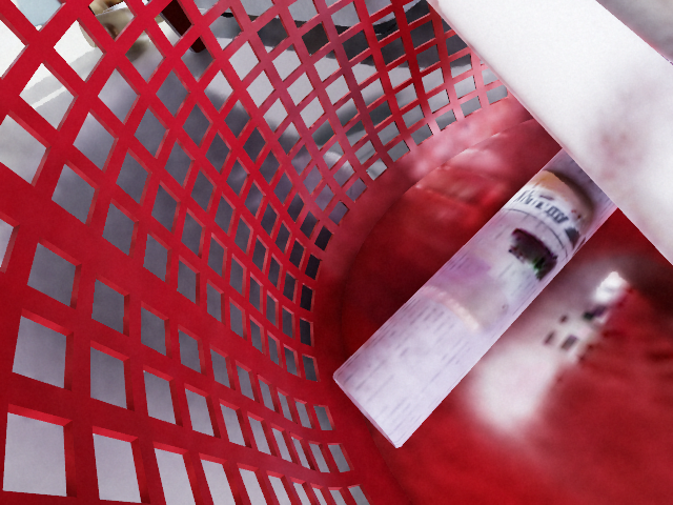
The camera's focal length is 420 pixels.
> Is the gap between the camera and the large red basket seen at x=585, y=382 smaller than 60 cm?
yes
> Estimate the distance between the camera and the printed roll seen at x=453, y=336. (in centimeters) No need to be exact. Reply in plain English.
That's 21 cm.
> How far off is pixel x=368, y=203 from whoever took this picture (centimeters)? No need to be exact. Reply in plain English.
Close to 34 cm.
> Which has the larger depth value, pixel x=614, y=335 or pixel x=89, y=271? Reply in plain English.
Farther: pixel x=614, y=335
